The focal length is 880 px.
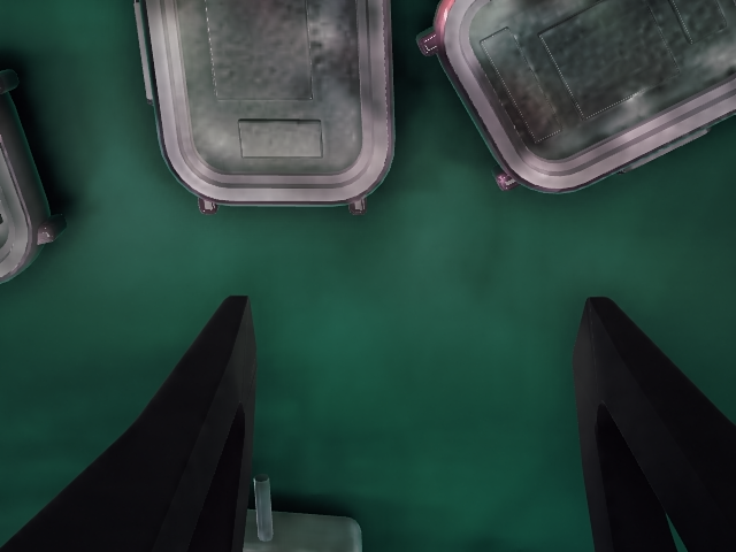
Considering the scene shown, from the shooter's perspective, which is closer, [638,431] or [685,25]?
[638,431]

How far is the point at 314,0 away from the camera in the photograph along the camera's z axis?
130 mm

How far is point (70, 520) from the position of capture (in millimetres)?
78

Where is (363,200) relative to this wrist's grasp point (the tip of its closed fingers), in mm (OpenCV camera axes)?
(-8, -19, 11)

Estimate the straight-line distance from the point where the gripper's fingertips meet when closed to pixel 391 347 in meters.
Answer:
0.033

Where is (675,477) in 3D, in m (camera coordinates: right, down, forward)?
(0.032, 0.021, 0.091)

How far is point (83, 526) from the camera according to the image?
7.8 cm

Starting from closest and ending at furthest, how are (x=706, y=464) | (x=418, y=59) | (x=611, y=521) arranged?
(x=706, y=464) < (x=611, y=521) < (x=418, y=59)

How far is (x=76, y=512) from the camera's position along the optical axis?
0.260ft

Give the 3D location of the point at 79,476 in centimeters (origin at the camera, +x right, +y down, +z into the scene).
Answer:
(-2.8, 1.9, 8.4)

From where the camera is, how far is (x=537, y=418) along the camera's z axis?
0.544ft

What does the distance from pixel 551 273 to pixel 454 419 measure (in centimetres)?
3.4

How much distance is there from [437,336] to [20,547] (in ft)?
0.312

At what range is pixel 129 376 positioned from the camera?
16.2 centimetres

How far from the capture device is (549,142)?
0.452 ft

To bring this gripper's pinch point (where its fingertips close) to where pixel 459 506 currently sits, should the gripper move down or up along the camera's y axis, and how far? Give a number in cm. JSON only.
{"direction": "down", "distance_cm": 3.9}

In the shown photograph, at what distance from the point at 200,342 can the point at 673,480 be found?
5.7cm

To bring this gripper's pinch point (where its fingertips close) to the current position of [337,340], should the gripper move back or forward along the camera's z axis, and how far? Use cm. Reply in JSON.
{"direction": "forward", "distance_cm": 3.1}

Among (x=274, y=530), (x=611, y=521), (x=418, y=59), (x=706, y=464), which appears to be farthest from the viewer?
(x=274, y=530)

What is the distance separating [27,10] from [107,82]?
1.6cm

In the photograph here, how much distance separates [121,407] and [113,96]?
0.058 meters

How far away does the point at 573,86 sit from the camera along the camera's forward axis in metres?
0.133

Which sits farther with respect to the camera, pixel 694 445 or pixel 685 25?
pixel 685 25

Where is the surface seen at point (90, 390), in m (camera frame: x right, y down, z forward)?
(-0.052, 0.021, 0.163)

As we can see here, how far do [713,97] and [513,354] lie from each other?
2.21 inches

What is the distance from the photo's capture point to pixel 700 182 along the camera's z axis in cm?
14.9
